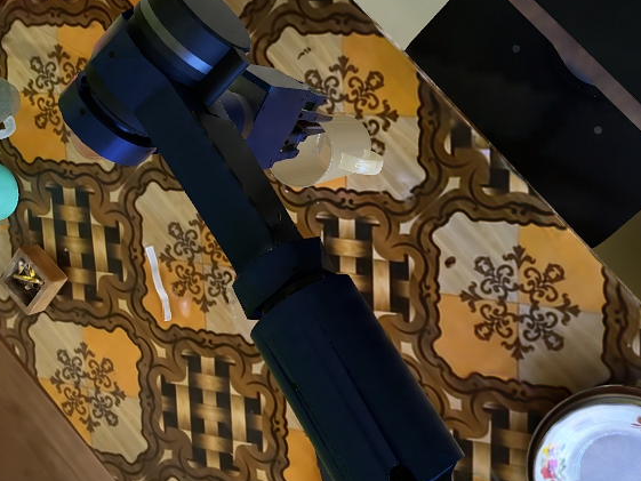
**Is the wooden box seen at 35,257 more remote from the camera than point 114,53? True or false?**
true

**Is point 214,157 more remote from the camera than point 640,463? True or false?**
false

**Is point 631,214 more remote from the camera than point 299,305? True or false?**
true

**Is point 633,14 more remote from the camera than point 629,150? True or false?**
false

